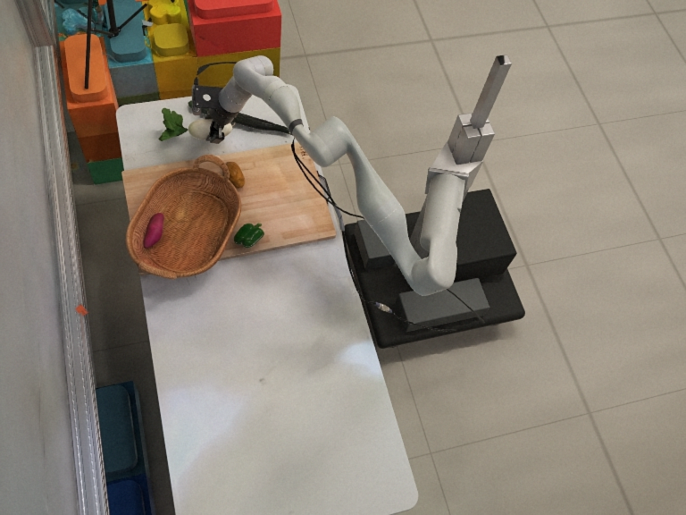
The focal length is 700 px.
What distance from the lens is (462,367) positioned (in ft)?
8.35

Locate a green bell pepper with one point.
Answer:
(242, 236)

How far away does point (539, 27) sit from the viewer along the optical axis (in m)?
3.42

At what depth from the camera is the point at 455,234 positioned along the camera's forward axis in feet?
5.95

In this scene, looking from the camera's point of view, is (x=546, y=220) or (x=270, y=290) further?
(x=546, y=220)

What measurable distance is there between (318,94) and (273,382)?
1596 mm

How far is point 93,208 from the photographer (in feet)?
8.82

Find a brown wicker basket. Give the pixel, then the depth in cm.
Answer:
(178, 193), 208.1 cm

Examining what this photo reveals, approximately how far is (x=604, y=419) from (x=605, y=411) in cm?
3.1

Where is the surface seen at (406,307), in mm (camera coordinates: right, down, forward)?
(218, 169, 2403)

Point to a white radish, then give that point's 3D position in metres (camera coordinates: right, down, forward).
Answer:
(204,128), at (-0.421, -0.391, 2.135)

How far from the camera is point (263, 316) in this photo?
6.404ft

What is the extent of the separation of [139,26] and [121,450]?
4.745 ft

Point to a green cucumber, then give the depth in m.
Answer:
(244,122), 2.225 m

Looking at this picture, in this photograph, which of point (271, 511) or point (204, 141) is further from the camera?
point (204, 141)

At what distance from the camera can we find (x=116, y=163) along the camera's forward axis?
8.716 ft

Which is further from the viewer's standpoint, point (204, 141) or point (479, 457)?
point (479, 457)

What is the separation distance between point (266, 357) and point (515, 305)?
1.05m

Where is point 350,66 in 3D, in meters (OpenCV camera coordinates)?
(0.034, -0.858, 3.170)

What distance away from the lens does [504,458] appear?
7.888 ft

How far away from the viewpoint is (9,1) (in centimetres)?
211.2
